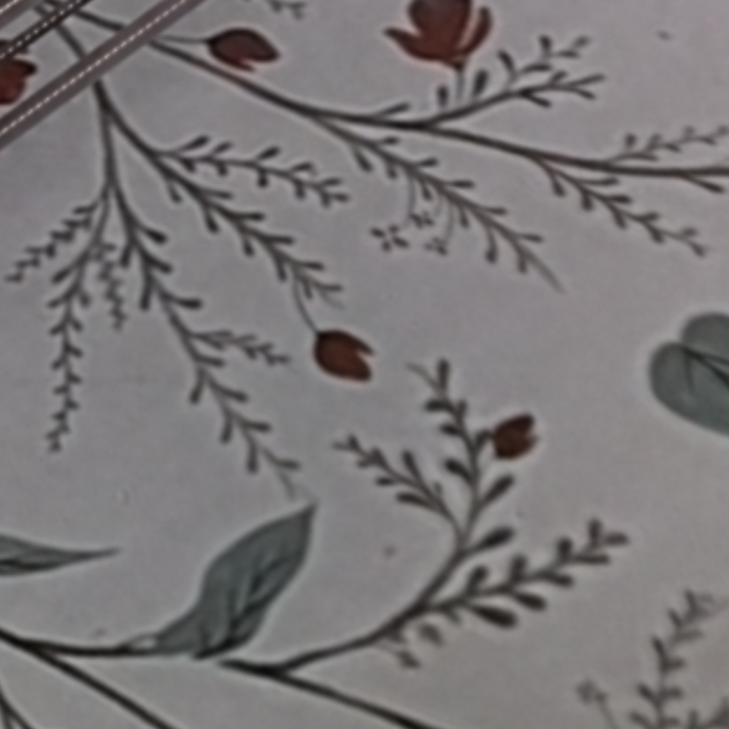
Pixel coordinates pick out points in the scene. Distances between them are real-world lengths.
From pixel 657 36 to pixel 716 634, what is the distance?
10.5 cm

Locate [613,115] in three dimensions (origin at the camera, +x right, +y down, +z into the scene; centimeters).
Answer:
(3.9, -3.9, 31.5)

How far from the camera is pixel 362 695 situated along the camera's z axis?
0.863 ft

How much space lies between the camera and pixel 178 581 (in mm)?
272

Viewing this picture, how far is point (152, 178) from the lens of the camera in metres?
0.310

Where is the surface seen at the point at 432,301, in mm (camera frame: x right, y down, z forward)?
(10, -9, 296)

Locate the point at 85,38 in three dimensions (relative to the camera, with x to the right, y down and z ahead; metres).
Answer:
(-0.046, -0.054, 0.326)

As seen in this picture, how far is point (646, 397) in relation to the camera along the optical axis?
28.7 cm

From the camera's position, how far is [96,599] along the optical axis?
271 millimetres

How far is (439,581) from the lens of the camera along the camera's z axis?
27.2 centimetres

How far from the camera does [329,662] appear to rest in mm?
265

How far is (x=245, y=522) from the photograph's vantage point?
27.7 centimetres

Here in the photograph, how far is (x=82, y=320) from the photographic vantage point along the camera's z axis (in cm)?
29.6
